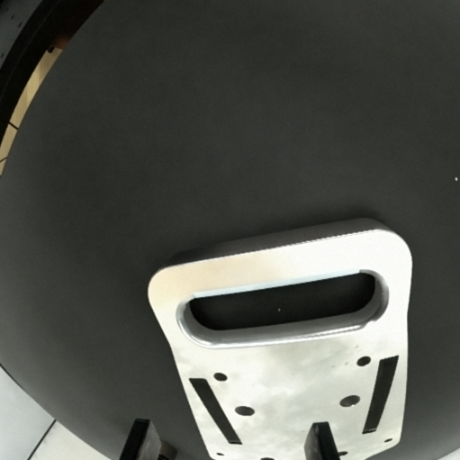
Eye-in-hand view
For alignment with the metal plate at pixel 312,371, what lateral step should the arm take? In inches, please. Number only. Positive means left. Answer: -1.7
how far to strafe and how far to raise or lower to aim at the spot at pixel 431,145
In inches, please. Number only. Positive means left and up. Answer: [-3.8, 4.9]
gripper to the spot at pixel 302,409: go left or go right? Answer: right
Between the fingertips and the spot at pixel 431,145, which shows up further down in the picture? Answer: the fingertips
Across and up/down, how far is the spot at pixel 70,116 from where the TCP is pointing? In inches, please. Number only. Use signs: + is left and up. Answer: [3.8, 5.8]
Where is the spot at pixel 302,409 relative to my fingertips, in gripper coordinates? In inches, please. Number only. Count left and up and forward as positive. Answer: [-1.8, -1.4, 1.4]
